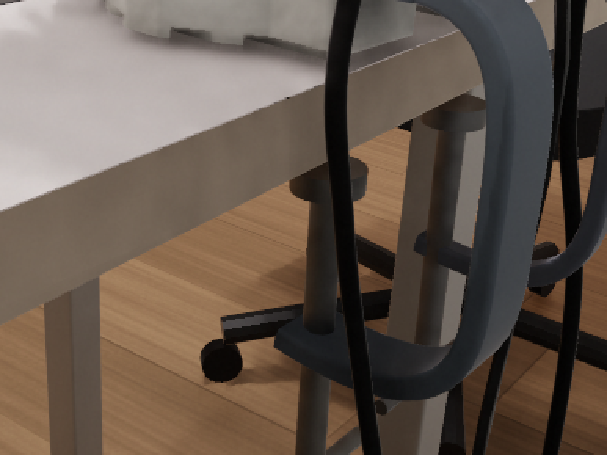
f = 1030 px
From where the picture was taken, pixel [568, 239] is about 30.8 centimetres away.
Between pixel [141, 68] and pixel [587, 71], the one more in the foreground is pixel [141, 68].
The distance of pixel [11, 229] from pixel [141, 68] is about 6.0 centimetres.
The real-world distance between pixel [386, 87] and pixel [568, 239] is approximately 9.1 centimetres.
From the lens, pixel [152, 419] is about 132.0 centimetres away.
